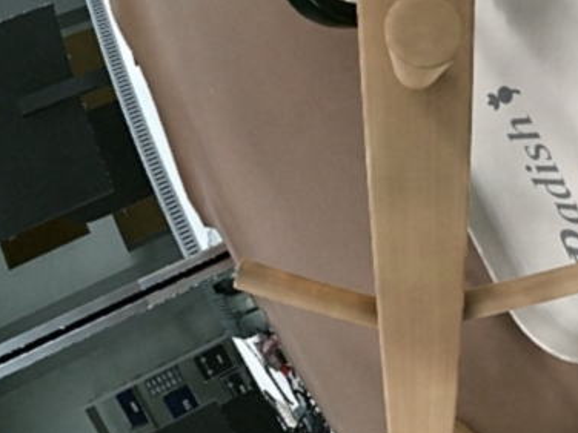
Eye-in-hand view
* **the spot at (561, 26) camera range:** 143 mm
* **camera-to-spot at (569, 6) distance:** 136 mm
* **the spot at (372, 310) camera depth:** 160 mm
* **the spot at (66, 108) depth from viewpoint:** 1318 mm
